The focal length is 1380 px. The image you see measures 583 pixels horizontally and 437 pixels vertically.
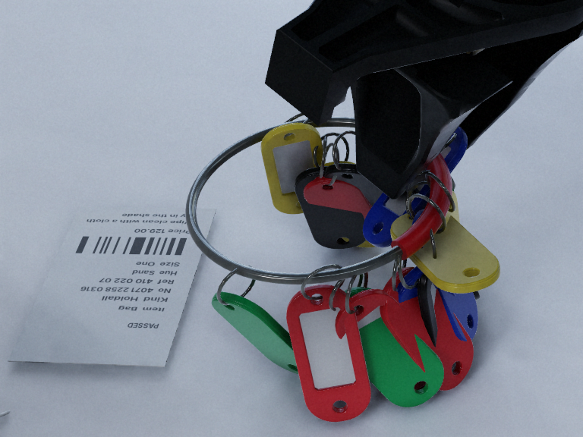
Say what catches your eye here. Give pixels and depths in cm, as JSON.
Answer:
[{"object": "white paper label", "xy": [119, 268], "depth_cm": 49.8}]

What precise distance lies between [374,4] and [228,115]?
229 millimetres

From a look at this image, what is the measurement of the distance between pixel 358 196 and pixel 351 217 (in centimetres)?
1.5

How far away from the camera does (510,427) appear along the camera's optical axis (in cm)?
41.9

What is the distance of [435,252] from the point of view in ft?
1.343

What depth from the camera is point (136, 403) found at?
44.2 cm

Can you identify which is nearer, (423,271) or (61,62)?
(423,271)

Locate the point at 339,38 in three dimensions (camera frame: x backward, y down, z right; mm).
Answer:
(-351, -46, 12)

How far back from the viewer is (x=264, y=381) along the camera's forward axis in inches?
17.56

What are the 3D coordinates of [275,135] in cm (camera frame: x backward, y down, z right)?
(-45.3, -2.7, -0.5)

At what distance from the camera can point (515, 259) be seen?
487 millimetres

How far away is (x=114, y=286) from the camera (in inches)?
19.26

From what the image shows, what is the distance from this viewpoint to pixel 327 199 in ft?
1.552

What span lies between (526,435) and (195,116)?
231 mm

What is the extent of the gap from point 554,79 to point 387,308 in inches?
8.39

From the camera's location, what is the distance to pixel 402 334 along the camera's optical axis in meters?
0.416

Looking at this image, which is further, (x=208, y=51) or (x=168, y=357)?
(x=208, y=51)

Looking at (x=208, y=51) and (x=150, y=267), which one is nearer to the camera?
(x=150, y=267)
